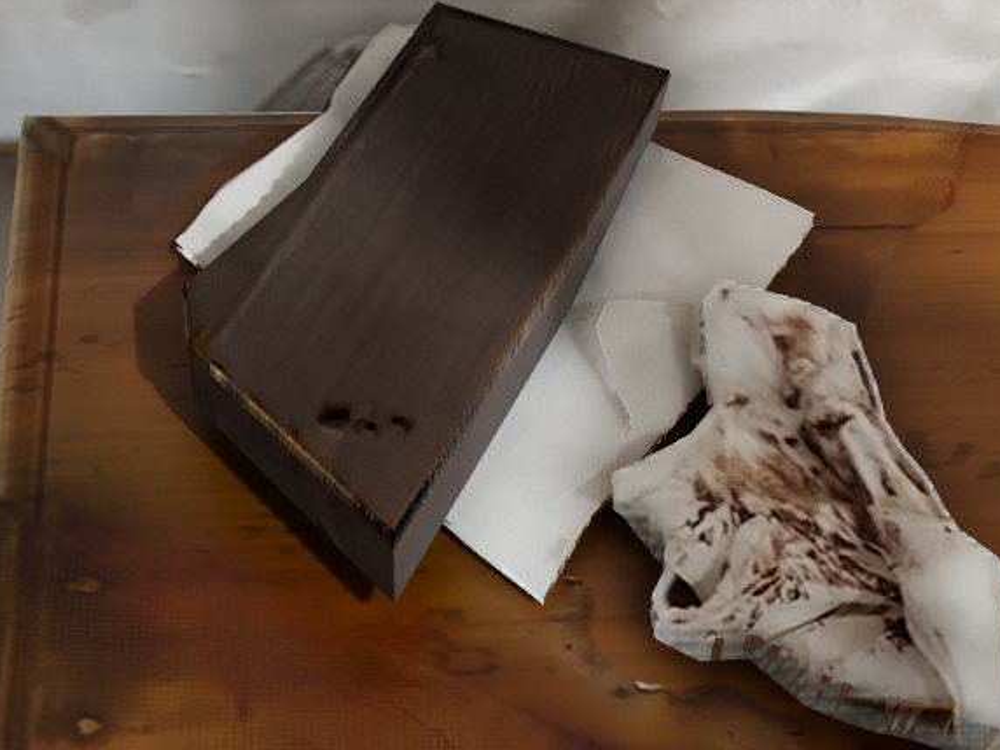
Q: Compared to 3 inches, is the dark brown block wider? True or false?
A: false
